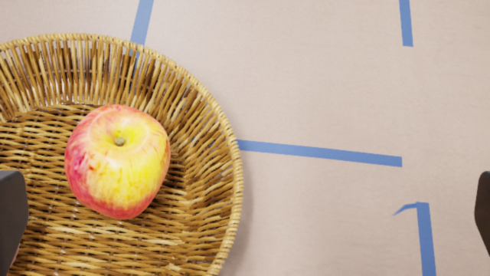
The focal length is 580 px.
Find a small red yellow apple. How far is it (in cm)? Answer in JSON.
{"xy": [106, 144], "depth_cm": 35.7}
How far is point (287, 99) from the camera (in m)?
0.482
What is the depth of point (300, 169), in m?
0.448
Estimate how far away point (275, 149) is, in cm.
45.6
